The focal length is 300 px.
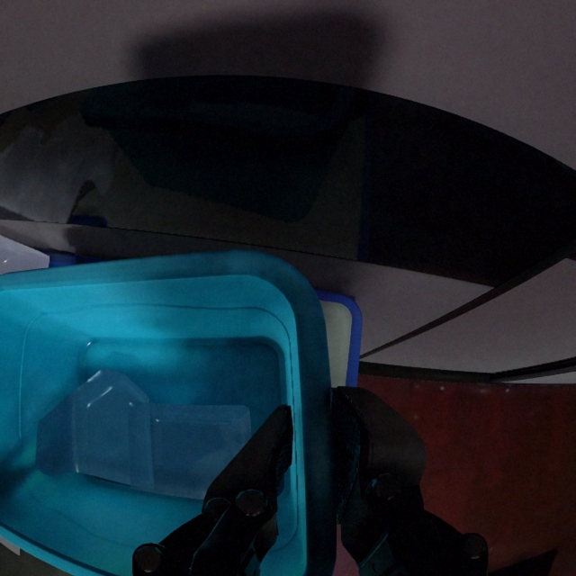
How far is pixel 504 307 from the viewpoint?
301 millimetres

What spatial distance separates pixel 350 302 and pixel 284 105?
15.9cm

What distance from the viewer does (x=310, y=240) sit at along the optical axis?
6.17 inches

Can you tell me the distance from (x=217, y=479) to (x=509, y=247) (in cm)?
16.1

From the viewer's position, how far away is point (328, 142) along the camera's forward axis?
9.0 cm

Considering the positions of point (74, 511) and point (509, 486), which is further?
point (509, 486)

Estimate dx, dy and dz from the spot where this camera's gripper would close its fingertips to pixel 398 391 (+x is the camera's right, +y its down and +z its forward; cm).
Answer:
(35.8, 29.6, 79.2)

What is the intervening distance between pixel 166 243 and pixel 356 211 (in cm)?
12.7

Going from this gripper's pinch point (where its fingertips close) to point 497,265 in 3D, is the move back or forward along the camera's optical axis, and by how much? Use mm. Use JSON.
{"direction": "forward", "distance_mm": 25}

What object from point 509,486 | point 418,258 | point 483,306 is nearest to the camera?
point 418,258

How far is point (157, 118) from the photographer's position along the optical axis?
86mm

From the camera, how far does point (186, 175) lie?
11.7cm

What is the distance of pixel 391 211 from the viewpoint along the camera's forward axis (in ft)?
0.391

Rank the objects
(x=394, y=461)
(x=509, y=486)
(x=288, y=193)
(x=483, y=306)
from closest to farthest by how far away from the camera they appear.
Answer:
(x=394, y=461) < (x=288, y=193) < (x=483, y=306) < (x=509, y=486)

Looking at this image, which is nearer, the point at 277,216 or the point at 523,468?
the point at 277,216

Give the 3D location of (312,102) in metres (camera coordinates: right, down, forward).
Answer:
(0.007, -0.054, 0.075)

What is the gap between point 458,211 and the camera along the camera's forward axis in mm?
108

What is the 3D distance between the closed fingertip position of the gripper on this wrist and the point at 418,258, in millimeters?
99

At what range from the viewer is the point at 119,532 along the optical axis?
10.0 cm

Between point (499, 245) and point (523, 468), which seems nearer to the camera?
point (499, 245)

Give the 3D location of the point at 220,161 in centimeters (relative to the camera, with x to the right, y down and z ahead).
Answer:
(-2.6, -4.9, 10.7)

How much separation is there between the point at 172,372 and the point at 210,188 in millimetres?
128

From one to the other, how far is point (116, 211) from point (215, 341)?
0.346 feet

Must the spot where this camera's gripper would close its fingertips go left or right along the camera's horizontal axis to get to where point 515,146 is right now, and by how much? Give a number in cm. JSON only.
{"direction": "right", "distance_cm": 6.5}

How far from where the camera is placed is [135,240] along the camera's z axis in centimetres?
19.0

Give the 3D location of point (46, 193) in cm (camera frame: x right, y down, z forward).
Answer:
(-15.2, -5.9, 13.9)

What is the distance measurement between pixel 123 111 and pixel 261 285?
0.276ft
